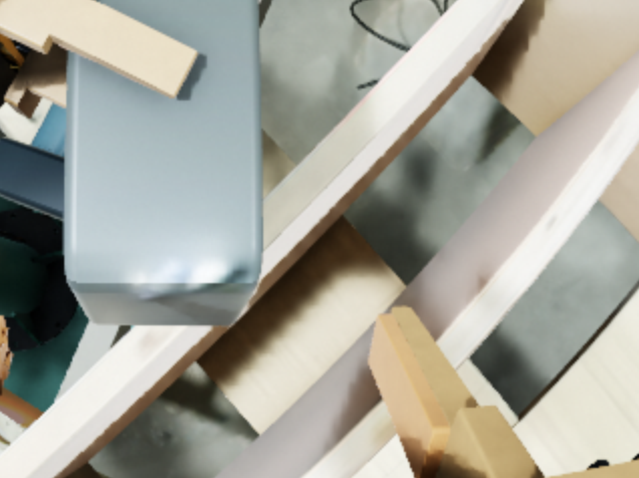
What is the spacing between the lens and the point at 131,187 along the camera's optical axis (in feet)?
0.539

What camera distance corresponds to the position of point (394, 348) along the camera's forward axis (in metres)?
0.121

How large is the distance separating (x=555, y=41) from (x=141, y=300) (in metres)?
0.420

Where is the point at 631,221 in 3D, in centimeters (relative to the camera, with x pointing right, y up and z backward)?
(30.1, 1.4, -59.4)

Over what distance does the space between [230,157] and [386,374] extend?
0.245ft

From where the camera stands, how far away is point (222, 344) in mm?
574

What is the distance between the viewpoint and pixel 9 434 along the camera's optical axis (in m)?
0.586

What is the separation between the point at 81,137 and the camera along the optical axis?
0.161m

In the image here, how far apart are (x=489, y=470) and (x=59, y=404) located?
249 mm

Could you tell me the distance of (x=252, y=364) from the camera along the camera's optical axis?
1.883 ft

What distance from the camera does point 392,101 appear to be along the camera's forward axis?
0.320 meters

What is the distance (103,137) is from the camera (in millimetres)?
163

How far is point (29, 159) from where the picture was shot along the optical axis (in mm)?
520

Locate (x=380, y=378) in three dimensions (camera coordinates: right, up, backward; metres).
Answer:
(0.012, -0.027, -0.128)

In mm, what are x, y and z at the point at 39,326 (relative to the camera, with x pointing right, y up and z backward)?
(-470, -152, -1049)
